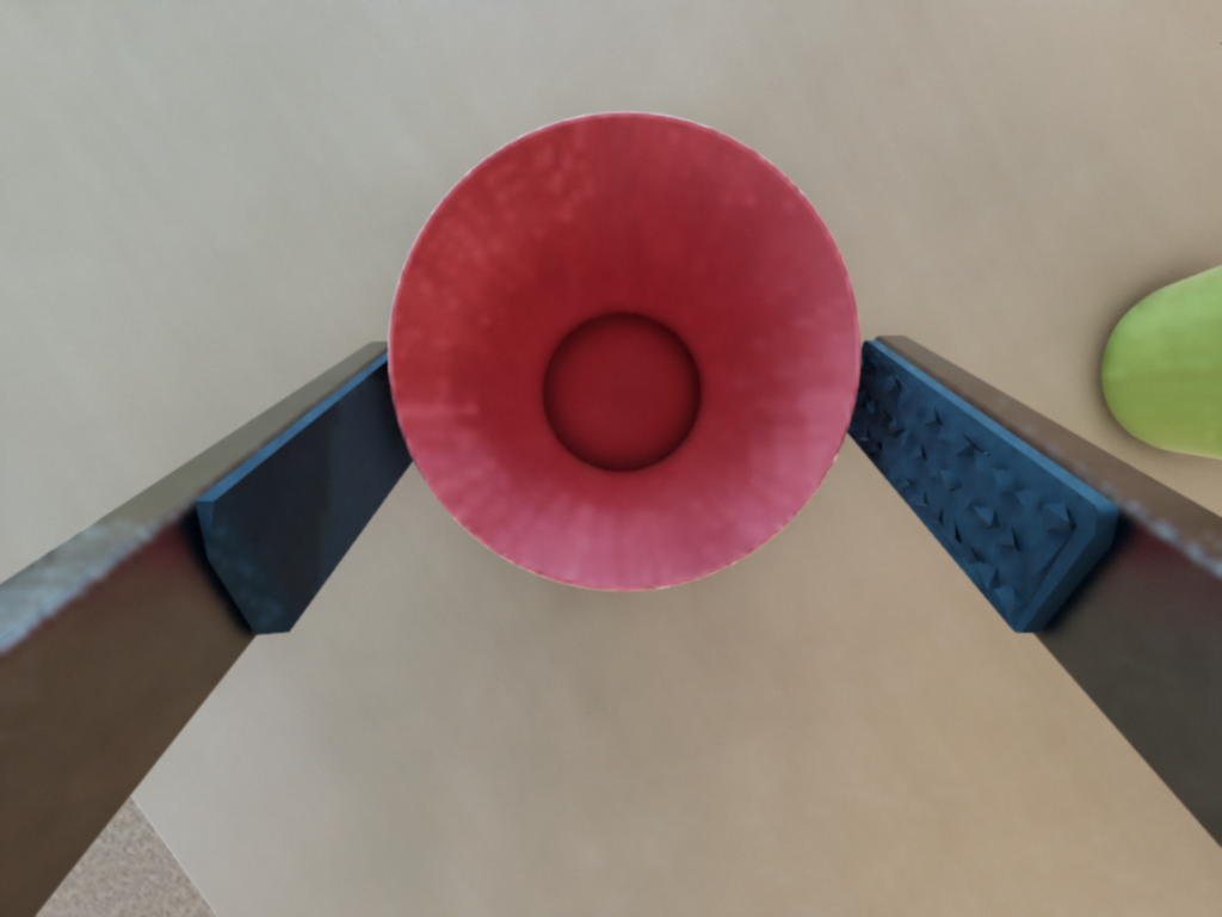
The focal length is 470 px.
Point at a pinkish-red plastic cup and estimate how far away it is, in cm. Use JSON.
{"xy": [598, 289], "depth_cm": 13.4}
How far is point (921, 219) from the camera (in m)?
0.152
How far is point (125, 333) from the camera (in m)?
0.160
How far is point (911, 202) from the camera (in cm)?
15.2
